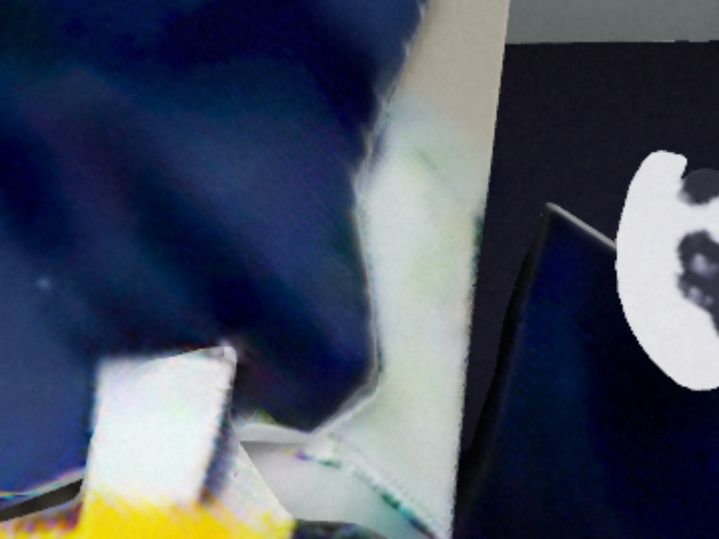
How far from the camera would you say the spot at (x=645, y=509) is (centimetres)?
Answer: ~32.9 centimetres.
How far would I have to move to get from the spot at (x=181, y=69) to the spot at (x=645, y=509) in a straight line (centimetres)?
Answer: ~31.6 centimetres.
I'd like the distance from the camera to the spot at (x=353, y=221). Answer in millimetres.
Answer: ~396 millimetres.
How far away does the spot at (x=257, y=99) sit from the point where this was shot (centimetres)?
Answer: ~39.4 centimetres.
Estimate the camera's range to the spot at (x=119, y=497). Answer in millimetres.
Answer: ~249 millimetres.
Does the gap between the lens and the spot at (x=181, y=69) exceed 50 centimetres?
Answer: No.
